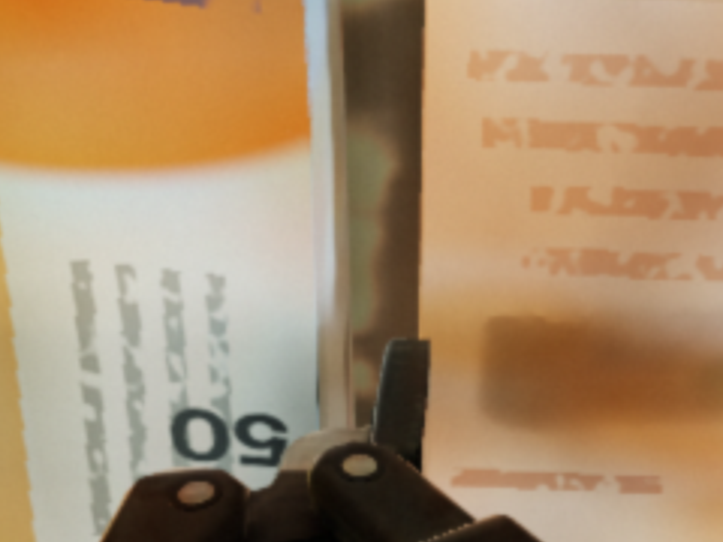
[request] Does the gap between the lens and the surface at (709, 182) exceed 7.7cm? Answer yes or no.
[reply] Yes.
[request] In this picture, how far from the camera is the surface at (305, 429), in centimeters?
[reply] Its depth is about 16.7cm.
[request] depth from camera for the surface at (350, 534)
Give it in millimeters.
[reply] The camera is 107mm from the surface at (350, 534).
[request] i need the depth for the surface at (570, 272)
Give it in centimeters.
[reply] Estimated at 17.0cm.
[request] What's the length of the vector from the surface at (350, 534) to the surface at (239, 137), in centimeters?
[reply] Close to 7.1cm.
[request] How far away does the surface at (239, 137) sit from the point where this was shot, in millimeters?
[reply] Roughly 154mm.
